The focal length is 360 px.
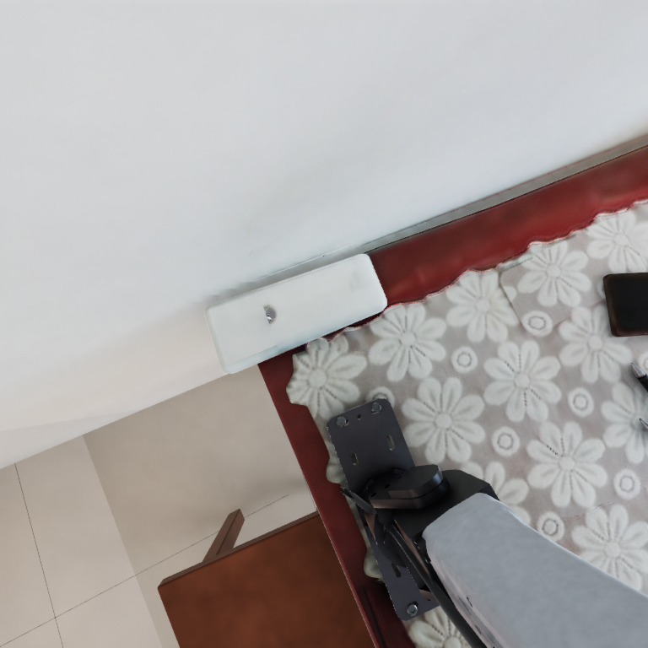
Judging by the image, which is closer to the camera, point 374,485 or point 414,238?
point 374,485

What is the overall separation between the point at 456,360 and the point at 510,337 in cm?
7.1

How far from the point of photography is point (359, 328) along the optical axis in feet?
1.321

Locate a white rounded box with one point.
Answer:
[251, 340]

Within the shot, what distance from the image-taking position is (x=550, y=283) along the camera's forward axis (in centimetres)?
42.6

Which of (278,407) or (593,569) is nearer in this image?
(593,569)

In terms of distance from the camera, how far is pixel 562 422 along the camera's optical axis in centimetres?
39.9

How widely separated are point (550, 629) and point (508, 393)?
0.301 m

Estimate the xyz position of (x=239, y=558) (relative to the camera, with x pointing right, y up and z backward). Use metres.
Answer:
(-0.154, -0.425, -0.645)

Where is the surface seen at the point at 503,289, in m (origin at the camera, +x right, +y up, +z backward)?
(0.212, 0.040, -0.421)

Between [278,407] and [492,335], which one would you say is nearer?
[278,407]

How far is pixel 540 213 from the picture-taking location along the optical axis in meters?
0.442

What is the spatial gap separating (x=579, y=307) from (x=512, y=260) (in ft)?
0.314

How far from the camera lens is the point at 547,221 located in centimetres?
44.1

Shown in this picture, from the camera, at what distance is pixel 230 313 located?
37.4cm

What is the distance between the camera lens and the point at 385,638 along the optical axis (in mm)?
354

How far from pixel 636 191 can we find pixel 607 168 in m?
0.047

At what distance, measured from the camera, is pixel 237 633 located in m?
0.625
